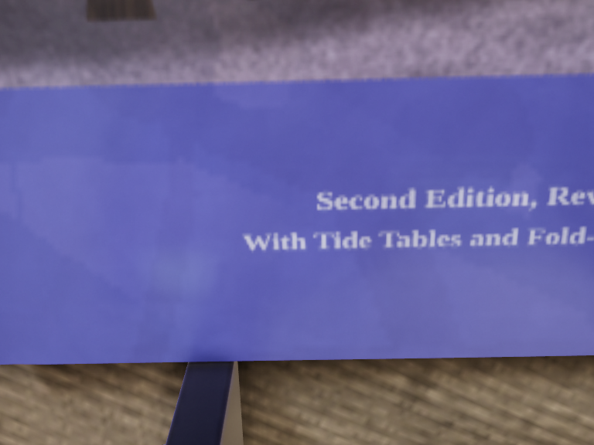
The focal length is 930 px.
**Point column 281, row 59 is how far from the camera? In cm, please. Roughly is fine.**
12 cm

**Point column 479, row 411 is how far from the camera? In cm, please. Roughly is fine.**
16 cm

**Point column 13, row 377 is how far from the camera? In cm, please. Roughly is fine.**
16 cm

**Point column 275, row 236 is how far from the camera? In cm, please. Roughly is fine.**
13 cm

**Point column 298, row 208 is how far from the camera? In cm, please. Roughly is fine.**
13 cm

